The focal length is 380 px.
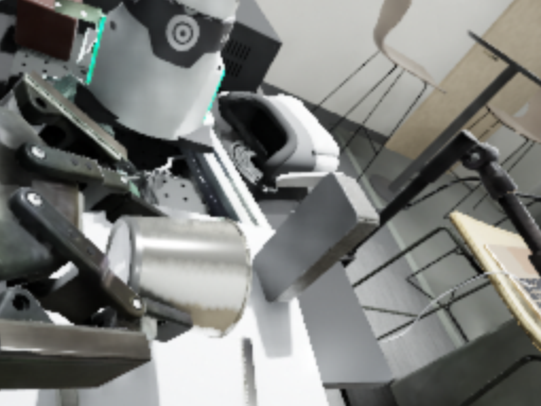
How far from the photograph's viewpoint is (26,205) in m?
0.119

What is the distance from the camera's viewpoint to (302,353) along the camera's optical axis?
332 mm

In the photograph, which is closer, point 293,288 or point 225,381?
point 225,381

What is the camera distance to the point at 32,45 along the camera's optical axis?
0.510m

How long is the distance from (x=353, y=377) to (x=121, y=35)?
447 mm

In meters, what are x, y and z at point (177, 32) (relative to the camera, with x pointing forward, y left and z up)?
(0.382, 0.099, 0.165)

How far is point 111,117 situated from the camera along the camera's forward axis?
420 millimetres

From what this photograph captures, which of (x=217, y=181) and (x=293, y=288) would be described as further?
(x=217, y=181)

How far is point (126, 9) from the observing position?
0.392 m

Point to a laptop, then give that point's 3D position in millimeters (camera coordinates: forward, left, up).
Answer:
(535, 294), at (854, -538, -200)

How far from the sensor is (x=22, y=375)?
0.326 ft

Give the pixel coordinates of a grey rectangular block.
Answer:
[295, 247]

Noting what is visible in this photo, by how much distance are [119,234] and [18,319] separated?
0.101 meters

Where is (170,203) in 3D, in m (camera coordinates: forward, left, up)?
(0.446, 0.127, -0.003)

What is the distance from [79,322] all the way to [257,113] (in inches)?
22.45

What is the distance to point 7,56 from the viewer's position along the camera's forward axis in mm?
493

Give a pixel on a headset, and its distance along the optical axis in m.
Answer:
(289, 134), 0.577 m

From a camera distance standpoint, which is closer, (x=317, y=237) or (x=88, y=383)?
(x=88, y=383)

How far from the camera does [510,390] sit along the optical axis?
1203 mm

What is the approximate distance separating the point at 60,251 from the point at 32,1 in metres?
0.505
